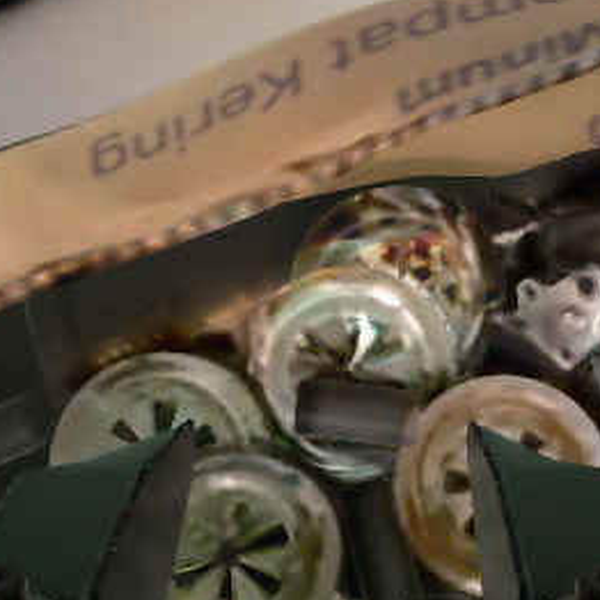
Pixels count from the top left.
<question>Distance, the short dark cylinder @ <369, 420> to the surface at <543, 35> (mm)?</question>
<answer>My estimate is 81 mm.</answer>
<question>Distance, the surface at <360, 346> to the surface at <459, 65> (mm)?</question>
<answer>My estimate is 78 mm.</answer>
<question>Distance, the surface at <117, 214> to the surface at <248, 585> (mm)?</question>
<answer>My estimate is 78 mm.</answer>
